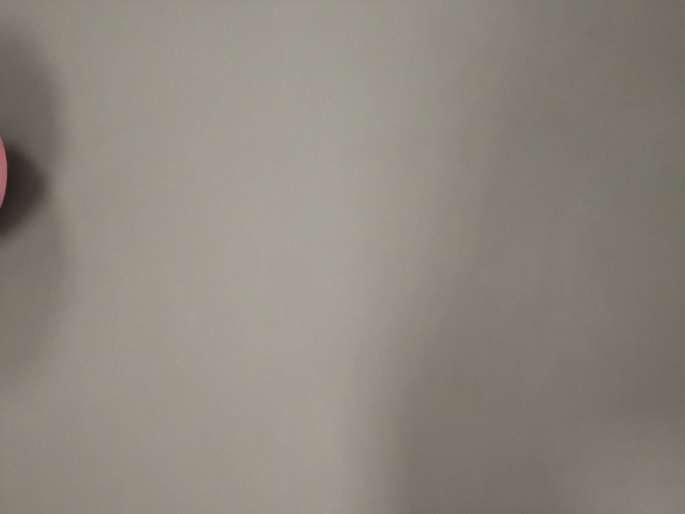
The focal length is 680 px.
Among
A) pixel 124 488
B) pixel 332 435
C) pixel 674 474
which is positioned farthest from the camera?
pixel 124 488

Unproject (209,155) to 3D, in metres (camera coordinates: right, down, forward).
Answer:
(-0.049, -0.037, 0.248)

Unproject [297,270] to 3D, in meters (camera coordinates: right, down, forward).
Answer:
(-0.016, 0.005, 0.238)

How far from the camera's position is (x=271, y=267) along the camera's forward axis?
9.47 inches

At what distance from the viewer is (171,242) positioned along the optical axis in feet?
0.828

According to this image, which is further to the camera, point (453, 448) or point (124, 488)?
point (124, 488)

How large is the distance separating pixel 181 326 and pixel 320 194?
0.072m

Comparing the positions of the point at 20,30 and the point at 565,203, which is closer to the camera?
the point at 565,203

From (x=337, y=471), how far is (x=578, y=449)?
7.9cm

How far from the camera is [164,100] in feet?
0.834

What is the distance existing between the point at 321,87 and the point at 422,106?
37 millimetres

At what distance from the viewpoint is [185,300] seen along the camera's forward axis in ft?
0.820

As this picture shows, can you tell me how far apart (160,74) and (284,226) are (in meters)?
0.077

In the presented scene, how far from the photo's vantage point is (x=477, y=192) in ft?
0.722

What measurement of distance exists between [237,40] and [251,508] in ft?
0.551

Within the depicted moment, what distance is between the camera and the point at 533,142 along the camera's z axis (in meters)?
0.215

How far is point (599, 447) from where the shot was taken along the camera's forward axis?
208 millimetres

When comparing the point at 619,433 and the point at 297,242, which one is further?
the point at 297,242

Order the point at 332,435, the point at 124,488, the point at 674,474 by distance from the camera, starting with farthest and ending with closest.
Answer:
the point at 124,488 → the point at 332,435 → the point at 674,474

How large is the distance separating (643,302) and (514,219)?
0.151 ft

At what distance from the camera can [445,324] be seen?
22.2 centimetres

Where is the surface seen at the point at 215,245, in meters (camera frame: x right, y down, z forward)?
(-0.046, -0.004, 0.247)

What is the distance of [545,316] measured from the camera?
21.3 centimetres
